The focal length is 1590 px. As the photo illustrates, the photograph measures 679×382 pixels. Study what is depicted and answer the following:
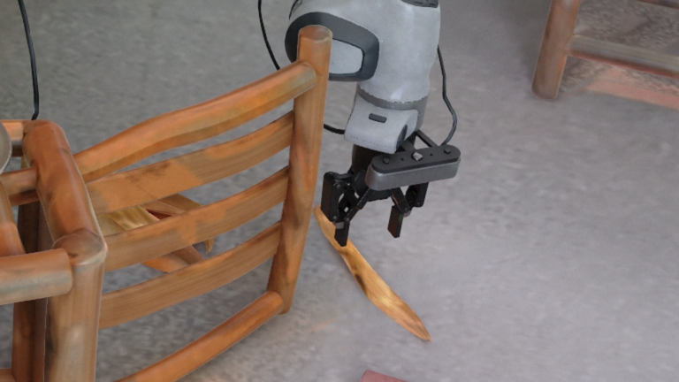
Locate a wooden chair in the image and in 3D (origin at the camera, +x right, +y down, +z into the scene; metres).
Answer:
(67, 283), at (-0.241, 0.082, 1.409)

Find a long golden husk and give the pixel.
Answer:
(366,280)

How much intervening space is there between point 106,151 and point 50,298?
0.194m

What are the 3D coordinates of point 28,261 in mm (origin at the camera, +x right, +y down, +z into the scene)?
(-274, 62, 1399)

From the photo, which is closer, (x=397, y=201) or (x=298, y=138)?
(x=298, y=138)

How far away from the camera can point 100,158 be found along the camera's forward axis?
61.79 inches

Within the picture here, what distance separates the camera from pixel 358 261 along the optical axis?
208.1cm

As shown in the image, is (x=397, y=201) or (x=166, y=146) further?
(x=397, y=201)

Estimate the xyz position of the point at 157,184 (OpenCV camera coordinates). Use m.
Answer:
(-0.196, -0.007, 1.711)

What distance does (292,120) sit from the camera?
1.832 m

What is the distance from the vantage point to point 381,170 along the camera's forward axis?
73.34 inches

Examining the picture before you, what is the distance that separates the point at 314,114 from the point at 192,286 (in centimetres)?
24.3

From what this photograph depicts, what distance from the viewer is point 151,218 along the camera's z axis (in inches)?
81.00

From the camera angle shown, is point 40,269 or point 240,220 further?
point 240,220

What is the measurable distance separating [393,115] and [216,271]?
0.920ft

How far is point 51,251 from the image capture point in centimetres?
141.4

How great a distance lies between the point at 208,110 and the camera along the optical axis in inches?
65.30

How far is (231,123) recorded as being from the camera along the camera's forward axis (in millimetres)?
1679

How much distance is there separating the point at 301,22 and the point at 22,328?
1.554 feet
